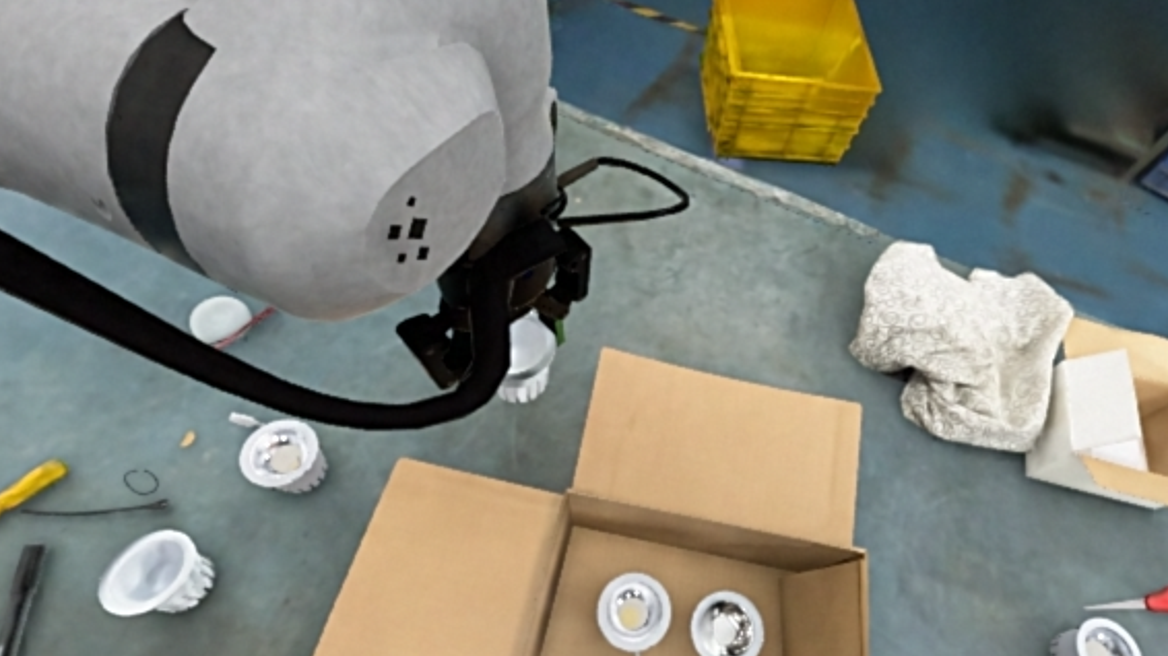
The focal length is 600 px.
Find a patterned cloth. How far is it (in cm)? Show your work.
Location: (950, 351)
Edges: (859, 321), (1052, 371)
Size in pixels = √((1052 - 859)² + (371 - 321)²) = 199 px
Real size ≈ 23.0 cm
Distance = focal length · real size / size in pixels = 600 · 23.0 / 199 = 69.3 cm
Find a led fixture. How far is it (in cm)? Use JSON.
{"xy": [715, 638], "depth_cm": 55.0}
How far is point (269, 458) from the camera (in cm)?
57.2
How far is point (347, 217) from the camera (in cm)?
18.0
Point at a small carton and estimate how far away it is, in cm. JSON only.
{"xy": [1107, 374], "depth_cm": 66.8}
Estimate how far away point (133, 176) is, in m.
0.173
